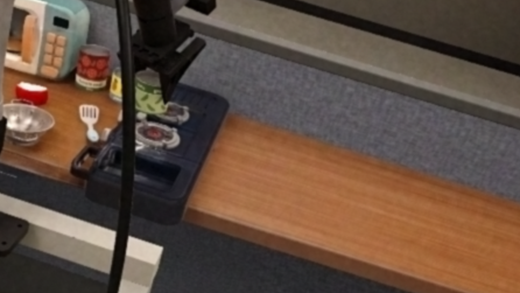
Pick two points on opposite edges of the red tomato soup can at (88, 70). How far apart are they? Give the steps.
True size ≈ 6.0 cm
Edges: (77, 69), (107, 74)
Size in pixels = √((107 − 77)² + (74 − 69)²) = 30 px
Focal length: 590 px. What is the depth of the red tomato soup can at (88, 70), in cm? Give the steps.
Depth = focal length × true size / size in pixels = 590 × 6.0 / 30 = 118.0 cm
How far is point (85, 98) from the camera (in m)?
1.15
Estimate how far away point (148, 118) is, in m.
1.05
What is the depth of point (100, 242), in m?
0.78
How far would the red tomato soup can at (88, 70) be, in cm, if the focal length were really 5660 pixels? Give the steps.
Depth = focal length × true size / size in pixels = 5660 × 6.0 / 30 = 1132.0 cm
